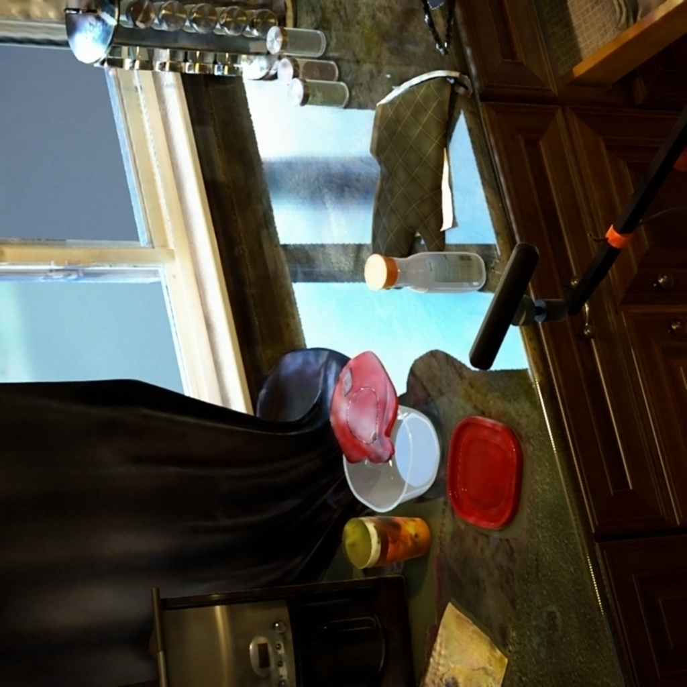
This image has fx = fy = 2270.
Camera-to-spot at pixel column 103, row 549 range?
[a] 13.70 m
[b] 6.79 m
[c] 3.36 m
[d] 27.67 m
[c]
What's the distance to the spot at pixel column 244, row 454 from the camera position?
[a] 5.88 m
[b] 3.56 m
[b]
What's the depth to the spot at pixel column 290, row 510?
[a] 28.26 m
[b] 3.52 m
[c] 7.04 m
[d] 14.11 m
[b]
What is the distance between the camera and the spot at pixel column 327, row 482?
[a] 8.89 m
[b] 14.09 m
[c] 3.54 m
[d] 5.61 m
[c]
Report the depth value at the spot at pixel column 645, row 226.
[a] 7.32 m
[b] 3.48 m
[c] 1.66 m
[b]
